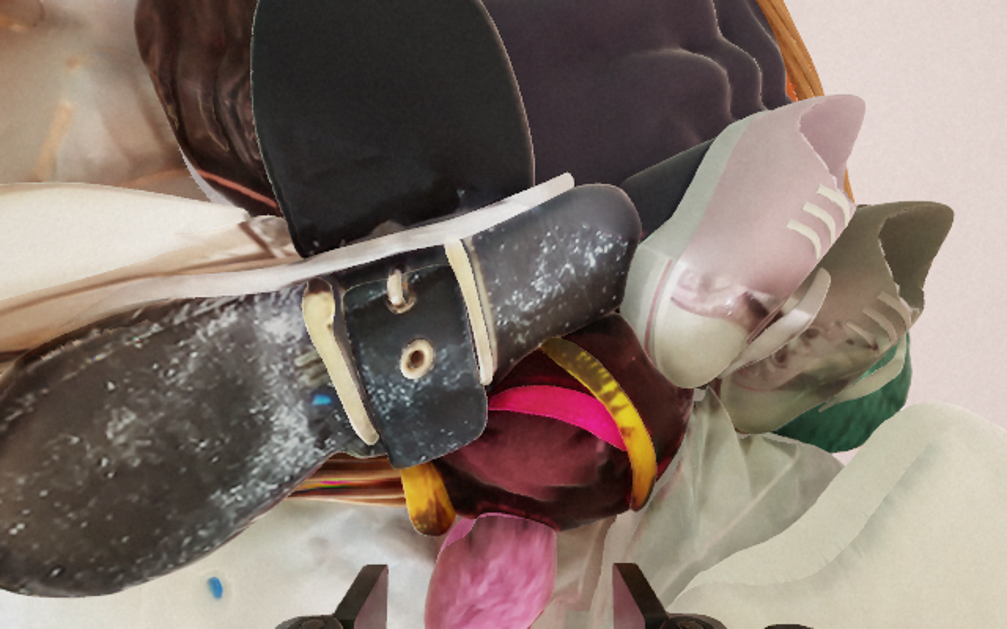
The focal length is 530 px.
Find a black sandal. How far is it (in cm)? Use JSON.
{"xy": [128, 447], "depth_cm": 13.0}
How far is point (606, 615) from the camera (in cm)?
18.8
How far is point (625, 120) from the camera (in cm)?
31.3
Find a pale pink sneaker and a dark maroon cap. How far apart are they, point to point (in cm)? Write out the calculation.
Pale pink sneaker: at (685, 299), depth ≈ 19.6 cm
Dark maroon cap: at (568, 400), depth ≈ 17.8 cm
Difference across the image ≈ 5.7 cm
Depth difference = 19.6 − 17.8 = 1.8 cm
Total distance = √(difference across the image² + depth difference²) = √(5.7² + 1.8²) = 6.0 cm
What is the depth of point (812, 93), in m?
0.41
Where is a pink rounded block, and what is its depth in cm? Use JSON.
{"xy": [501, 579], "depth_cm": 16.1}
